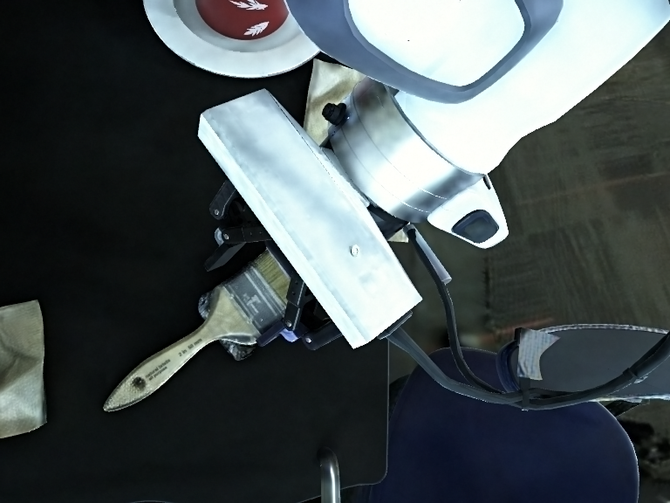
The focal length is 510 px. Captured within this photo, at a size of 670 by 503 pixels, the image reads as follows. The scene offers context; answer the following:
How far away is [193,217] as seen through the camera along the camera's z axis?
44.8cm

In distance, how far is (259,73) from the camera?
0.476 meters

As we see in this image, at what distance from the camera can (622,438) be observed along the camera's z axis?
2.136ft

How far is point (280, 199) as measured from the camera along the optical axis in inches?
9.42

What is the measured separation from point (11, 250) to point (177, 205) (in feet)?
0.452

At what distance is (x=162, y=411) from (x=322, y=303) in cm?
23.2

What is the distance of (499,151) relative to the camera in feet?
0.869

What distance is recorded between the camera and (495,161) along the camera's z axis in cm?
27.2

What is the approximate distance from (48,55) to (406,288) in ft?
1.386

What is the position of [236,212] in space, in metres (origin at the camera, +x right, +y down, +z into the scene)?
(-0.075, -0.030, 0.391)

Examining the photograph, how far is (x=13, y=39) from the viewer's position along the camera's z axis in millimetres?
469

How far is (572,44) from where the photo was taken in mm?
213

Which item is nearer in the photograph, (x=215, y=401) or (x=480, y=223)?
(x=480, y=223)

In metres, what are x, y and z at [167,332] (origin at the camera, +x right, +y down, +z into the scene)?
(-0.139, 0.067, 0.421)

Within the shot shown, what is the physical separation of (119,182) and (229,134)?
0.814 feet

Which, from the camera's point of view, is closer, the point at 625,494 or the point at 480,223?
the point at 480,223

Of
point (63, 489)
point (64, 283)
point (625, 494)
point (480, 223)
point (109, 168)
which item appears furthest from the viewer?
point (625, 494)
